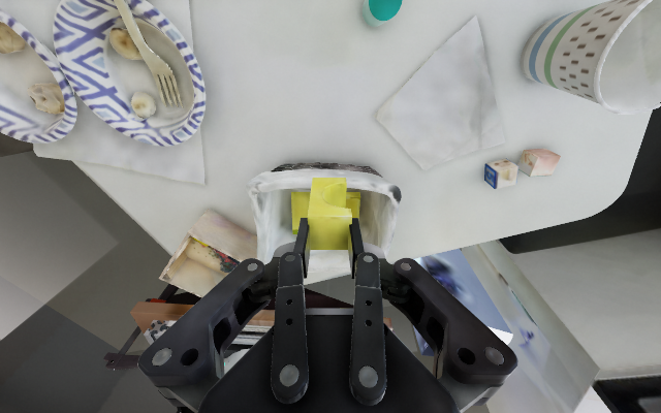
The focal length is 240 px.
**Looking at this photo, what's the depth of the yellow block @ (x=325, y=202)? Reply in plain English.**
In this image, the depth of the yellow block @ (x=325, y=202) is roughly 6.6 inches.

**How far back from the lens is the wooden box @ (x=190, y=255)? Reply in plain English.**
Seen from the camera, the wooden box @ (x=190, y=255) lies at a depth of 17.6 inches.

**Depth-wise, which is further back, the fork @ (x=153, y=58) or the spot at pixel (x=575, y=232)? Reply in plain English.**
From the camera's viewpoint, the farther of the fork @ (x=153, y=58) and the spot at pixel (x=575, y=232) is the spot at pixel (x=575, y=232).

